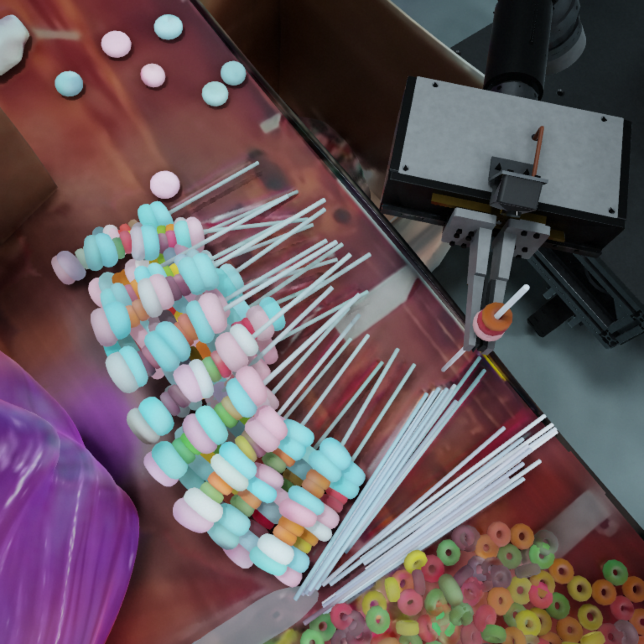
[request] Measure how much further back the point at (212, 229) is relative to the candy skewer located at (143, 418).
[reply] around 9.6 cm
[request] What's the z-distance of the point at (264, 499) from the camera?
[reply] around 40.6 cm
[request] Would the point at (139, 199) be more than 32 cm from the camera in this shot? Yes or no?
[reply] yes
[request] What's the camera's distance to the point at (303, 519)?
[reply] around 40.3 cm
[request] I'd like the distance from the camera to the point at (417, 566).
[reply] around 43.3 cm
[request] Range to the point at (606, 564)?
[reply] around 44.1 cm
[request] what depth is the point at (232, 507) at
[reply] around 40.4 cm
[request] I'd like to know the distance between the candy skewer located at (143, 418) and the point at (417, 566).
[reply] around 21.7 cm
